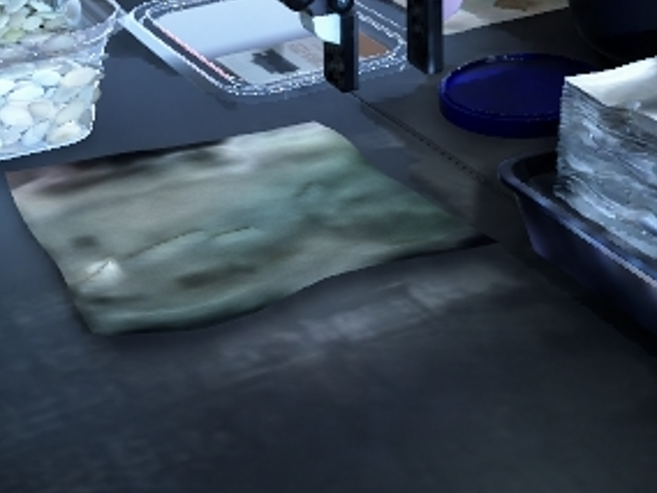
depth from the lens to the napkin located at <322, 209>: 74 cm.
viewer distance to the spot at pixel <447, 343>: 64 cm.
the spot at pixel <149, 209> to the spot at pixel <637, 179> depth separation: 12 cm.
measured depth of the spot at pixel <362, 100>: 86 cm.
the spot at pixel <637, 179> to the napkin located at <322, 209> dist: 16 cm.
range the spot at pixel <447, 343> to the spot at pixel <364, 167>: 16 cm.
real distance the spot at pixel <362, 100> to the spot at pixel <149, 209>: 16 cm.
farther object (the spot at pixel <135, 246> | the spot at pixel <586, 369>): The spot at pixel <135, 246>.
